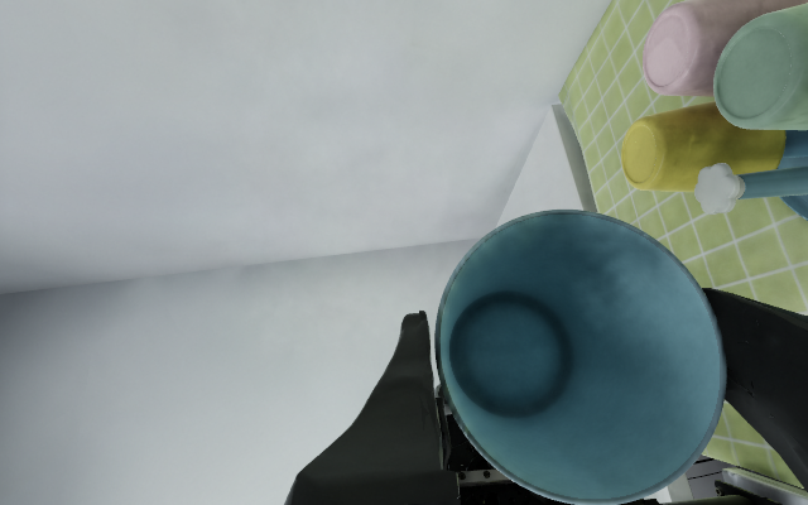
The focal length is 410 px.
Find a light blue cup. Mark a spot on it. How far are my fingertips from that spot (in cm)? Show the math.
Where the fingertips would meet: pixel (561, 328), depth ≈ 12.1 cm
Light blue cup: pixel (614, 361), depth ≈ 15.2 cm
Forward = object depth − fingertip depth = 15.2 − 12.1 = 3.1 cm
Right of the fingertips ≈ 3.1 cm
Down from the fingertips ≈ 1.8 cm
Distance = √(forward² + right² + down²) = √(3.1² + 3.1² + 1.8²) = 4.7 cm
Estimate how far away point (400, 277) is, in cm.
171.2
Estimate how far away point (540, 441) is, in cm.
14.5
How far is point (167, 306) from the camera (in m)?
1.689
